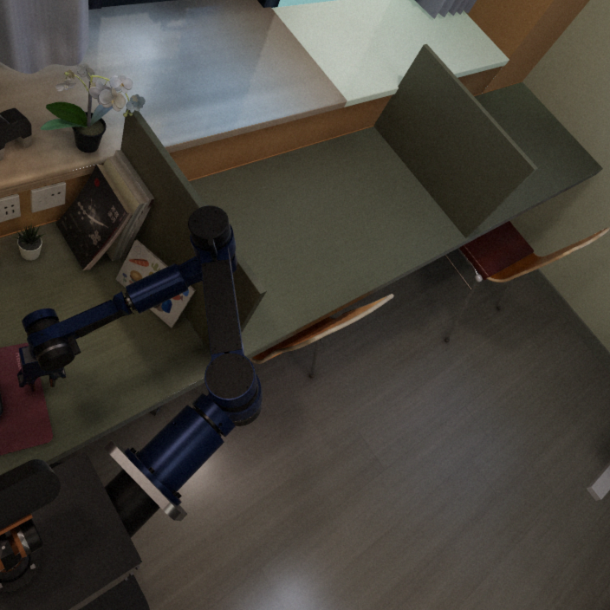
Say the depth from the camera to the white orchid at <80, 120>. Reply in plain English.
About 1.44m from the camera.
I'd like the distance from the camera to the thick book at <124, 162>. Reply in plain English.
Around 1.50m.
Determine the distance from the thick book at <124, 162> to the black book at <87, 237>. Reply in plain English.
About 0.23m, straight-line.
